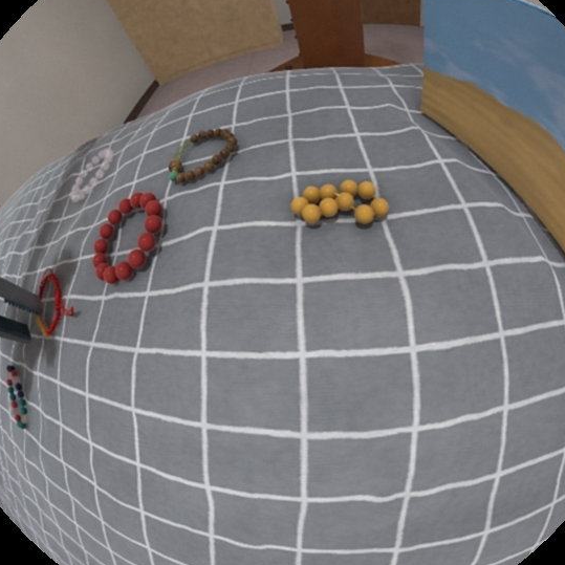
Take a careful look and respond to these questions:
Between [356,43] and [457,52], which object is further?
[356,43]

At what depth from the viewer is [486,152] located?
4.73 inches

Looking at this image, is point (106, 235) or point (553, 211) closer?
point (553, 211)

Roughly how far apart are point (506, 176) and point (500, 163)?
10 millimetres

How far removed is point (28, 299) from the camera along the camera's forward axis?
0.481ft

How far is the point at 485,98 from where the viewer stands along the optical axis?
0.09m

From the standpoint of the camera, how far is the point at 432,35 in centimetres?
9.0

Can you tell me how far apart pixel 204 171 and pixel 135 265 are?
3.30 inches

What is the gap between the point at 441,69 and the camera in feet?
0.35

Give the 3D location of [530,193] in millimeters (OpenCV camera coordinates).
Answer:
(158, -55, 100)

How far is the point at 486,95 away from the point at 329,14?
21.58 inches

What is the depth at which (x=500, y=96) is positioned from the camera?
0.08 m

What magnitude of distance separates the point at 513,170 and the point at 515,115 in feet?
0.12

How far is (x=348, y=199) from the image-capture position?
5.16 inches

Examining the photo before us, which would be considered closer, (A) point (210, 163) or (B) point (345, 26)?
(A) point (210, 163)

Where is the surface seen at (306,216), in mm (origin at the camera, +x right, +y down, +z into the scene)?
(13, -35, 133)

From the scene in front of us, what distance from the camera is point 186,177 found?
0.552 feet
